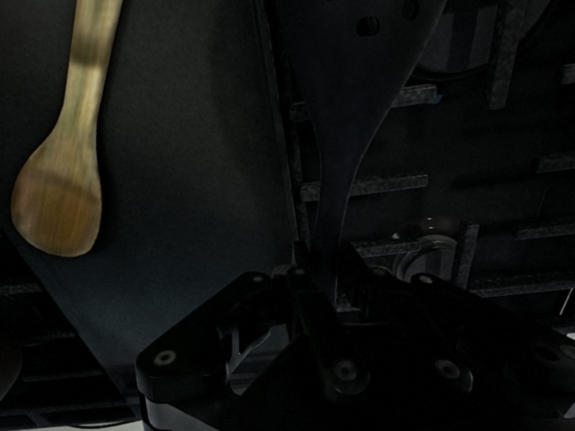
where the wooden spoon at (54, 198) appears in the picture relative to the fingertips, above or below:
above
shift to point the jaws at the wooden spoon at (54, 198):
18.6 centimetres to the left and 2.6 centimetres up
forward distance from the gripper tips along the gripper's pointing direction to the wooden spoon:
5.7 centimetres
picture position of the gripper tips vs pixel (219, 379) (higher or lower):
higher
